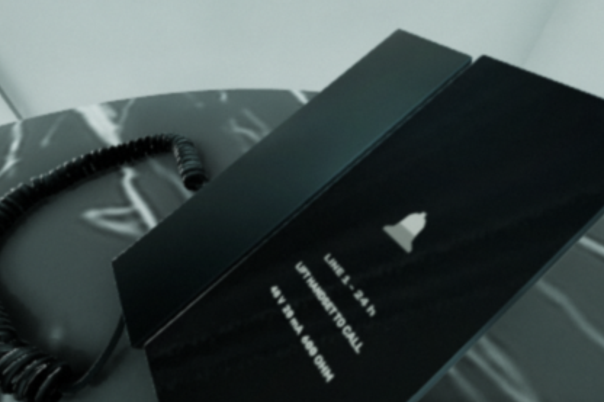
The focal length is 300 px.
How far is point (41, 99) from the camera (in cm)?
50.9
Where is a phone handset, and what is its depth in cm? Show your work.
Position in the image: (308, 151)
Opposite edges: (122, 309), (431, 40)
Size in pixels = √((431 − 122)² + (309 − 40)²) = 410 px
Physical size ≈ 18.9 cm
Distance from the camera = focal length × physical size / size in pixels = 300 × 18.9 / 410 = 13.8 cm
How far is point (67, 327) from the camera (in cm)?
15.0
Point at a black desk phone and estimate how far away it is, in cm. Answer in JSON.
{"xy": [495, 219], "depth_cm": 10.1}
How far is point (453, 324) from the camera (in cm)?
9.0
